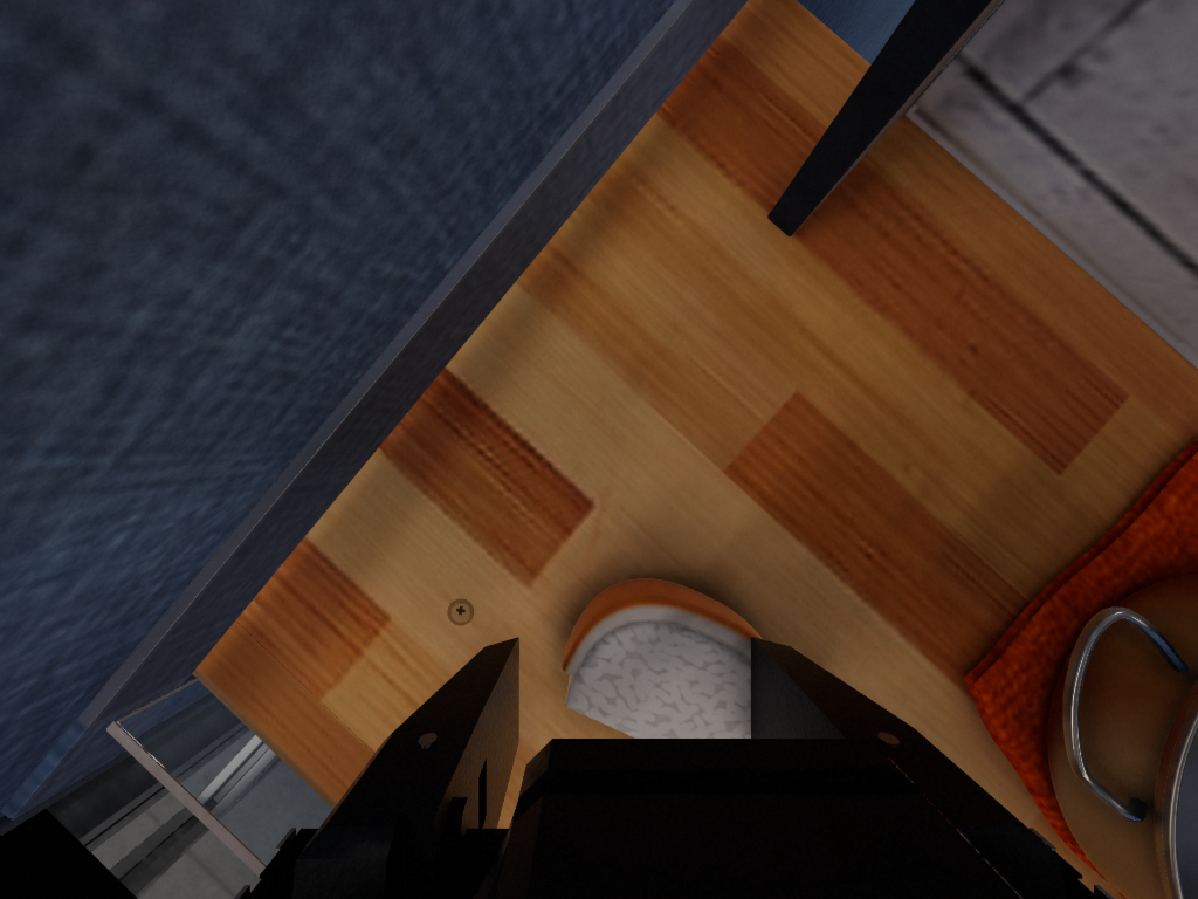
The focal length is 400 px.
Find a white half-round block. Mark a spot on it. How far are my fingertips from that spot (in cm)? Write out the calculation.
Where the fingertips would meet: pixel (635, 695), depth ≈ 9.5 cm
White half-round block: pixel (673, 668), depth ≈ 9.8 cm
Forward = object depth - fingertip depth = 9.8 - 9.5 = 0.3 cm
Right of the fingertips ≈ 1.0 cm
Down from the fingertips ≈ -0.4 cm
Straight-line distance = √(forward² + right² + down²) = √(0.3² + 1.0² + (-0.4)²) = 1.1 cm
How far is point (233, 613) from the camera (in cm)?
11.3
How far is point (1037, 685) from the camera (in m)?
0.111
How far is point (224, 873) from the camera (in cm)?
64.6
